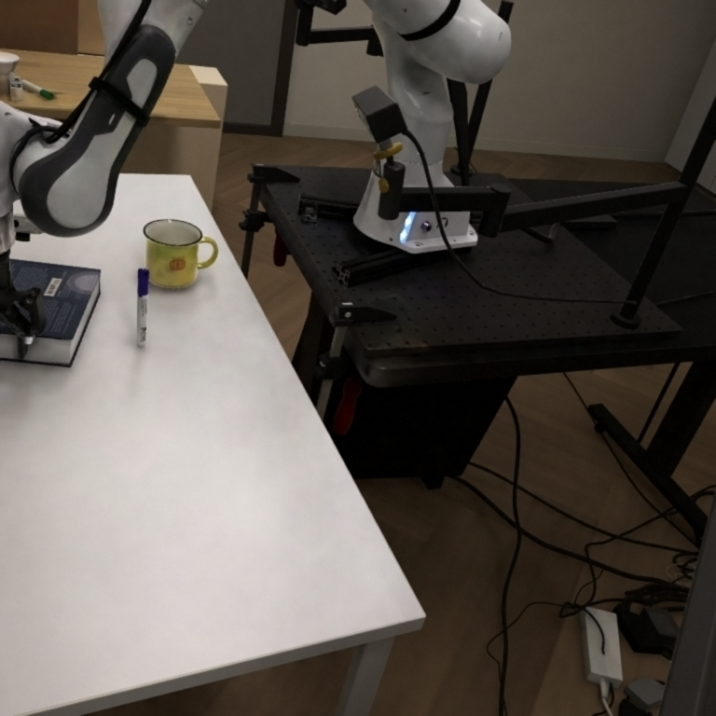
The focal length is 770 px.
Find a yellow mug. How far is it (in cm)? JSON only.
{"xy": [172, 257], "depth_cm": 126.8}
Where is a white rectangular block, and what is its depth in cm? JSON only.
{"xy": [597, 666], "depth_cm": 166.2}
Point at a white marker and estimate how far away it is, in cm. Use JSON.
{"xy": [143, 331], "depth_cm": 113.3}
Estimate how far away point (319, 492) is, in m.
0.973
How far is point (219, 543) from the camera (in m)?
0.876
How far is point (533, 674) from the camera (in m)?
1.656
